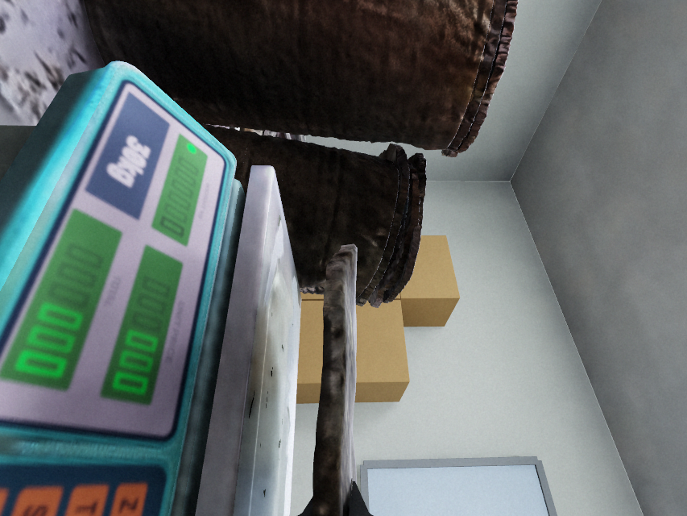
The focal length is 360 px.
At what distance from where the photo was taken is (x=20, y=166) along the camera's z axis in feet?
0.541

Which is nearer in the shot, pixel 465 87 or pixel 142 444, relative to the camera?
pixel 142 444

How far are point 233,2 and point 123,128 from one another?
214mm

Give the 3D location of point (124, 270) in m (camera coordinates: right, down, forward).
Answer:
(-0.101, 0.006, 0.170)

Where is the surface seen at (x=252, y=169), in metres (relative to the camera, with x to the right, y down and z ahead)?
(-0.067, -0.065, 0.268)

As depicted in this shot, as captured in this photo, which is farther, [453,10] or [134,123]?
[453,10]

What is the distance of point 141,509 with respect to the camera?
14.8 centimetres

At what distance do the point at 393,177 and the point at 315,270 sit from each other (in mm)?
141

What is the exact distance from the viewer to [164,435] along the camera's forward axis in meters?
0.165

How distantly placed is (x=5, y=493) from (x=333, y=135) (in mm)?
392

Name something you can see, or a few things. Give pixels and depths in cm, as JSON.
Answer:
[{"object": "brown cylinder", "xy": [462, 66], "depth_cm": 32.3}, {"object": "whitish weighing tray", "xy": [250, 482], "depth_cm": 19.6}]

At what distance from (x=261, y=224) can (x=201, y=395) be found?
0.359 ft

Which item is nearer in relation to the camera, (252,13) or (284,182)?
(252,13)

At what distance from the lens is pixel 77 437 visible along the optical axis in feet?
0.447

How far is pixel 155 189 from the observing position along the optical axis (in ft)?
0.647

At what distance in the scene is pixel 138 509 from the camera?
0.484 ft

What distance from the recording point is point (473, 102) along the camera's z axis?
0.341 meters

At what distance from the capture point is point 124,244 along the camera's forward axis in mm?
173
